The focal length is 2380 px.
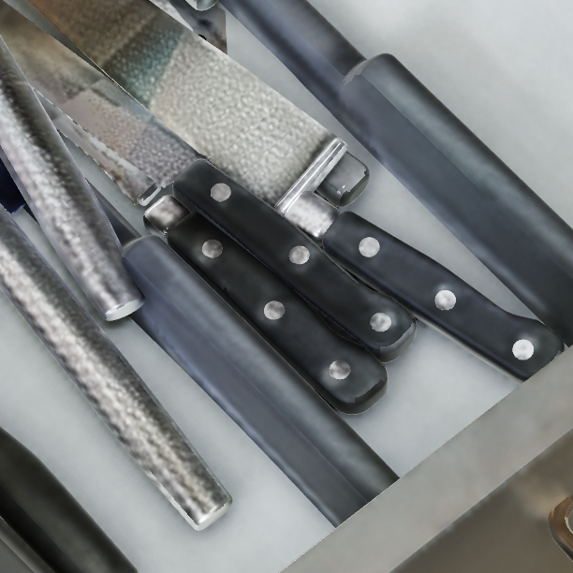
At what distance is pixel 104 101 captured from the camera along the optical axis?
2.954 feet

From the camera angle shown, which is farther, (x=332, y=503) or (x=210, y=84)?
(x=210, y=84)

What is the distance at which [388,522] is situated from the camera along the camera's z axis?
0.672 meters

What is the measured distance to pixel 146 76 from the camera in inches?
35.12

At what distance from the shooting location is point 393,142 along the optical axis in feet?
2.883

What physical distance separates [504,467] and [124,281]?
0.698 ft

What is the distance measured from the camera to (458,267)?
2.866 feet

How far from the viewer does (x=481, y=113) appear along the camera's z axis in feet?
2.956

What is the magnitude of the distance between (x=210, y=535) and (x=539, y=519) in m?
0.142

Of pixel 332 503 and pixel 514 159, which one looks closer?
pixel 332 503

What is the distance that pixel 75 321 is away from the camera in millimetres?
838

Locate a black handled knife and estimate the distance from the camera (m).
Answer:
[158, 73], 0.891 m

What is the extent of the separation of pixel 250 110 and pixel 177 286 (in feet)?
0.276

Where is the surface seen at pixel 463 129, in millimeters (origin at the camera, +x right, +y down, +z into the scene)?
(64, -56, 858)

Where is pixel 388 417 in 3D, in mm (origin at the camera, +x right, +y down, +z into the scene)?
(36, 46, 848)

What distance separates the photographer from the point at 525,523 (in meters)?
0.727

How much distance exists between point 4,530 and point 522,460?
0.215 m

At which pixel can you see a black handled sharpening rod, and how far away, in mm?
[24,510], 810 mm

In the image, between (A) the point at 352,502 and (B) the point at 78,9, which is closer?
(A) the point at 352,502
